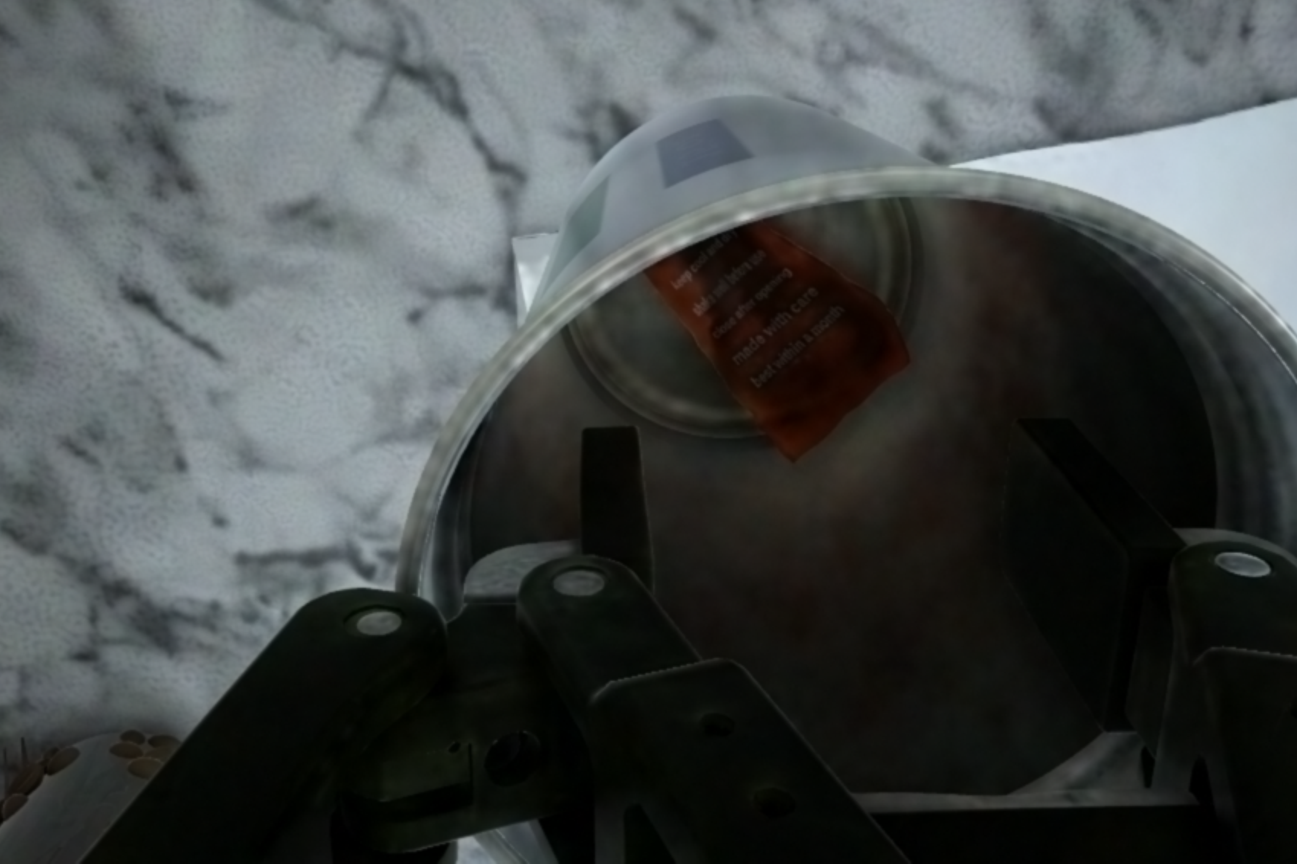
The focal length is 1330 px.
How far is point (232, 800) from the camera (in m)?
0.095
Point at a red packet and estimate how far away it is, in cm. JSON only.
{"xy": [757, 286], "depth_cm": 23.4}
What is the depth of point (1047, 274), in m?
0.179
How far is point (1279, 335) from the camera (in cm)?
12.1
